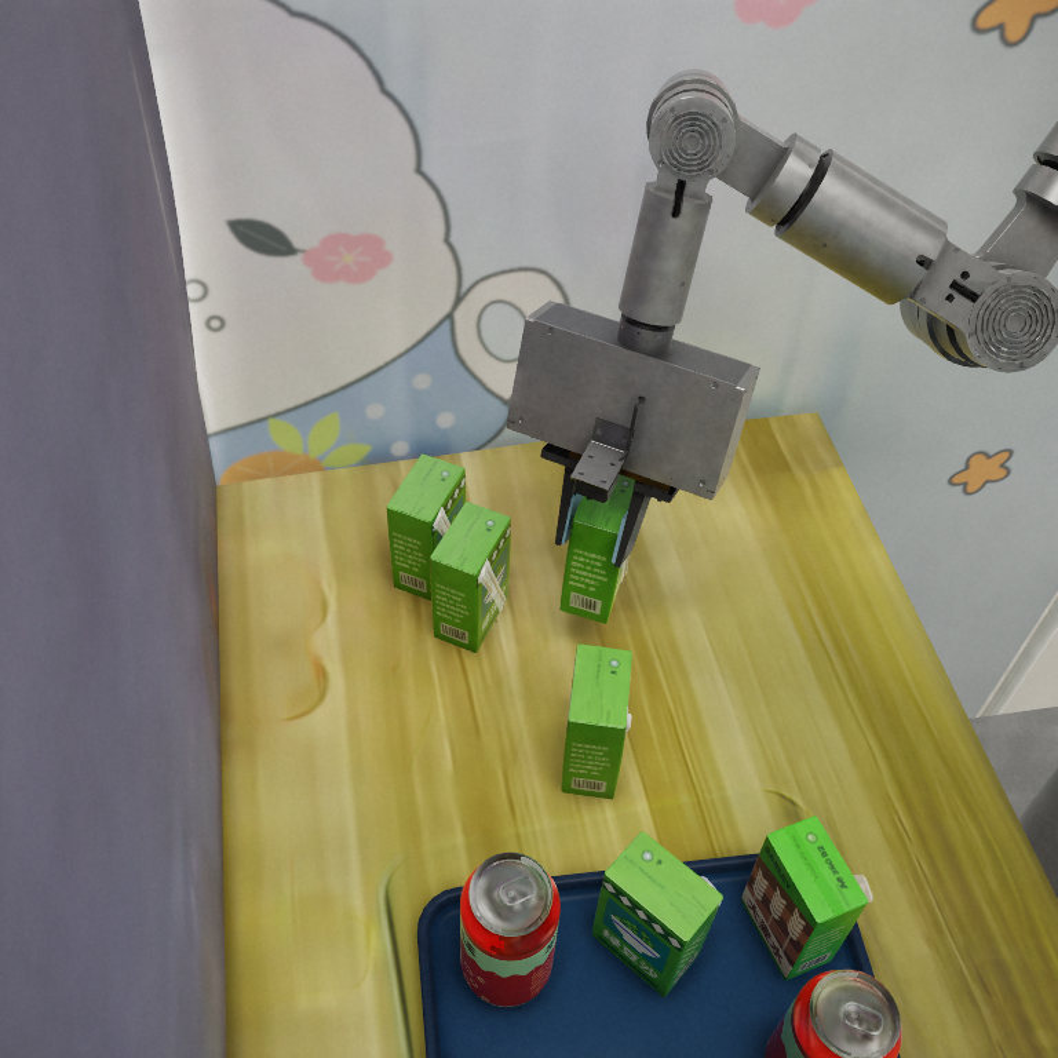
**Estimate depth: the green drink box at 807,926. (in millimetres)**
715 mm

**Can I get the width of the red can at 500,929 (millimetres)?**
59 mm

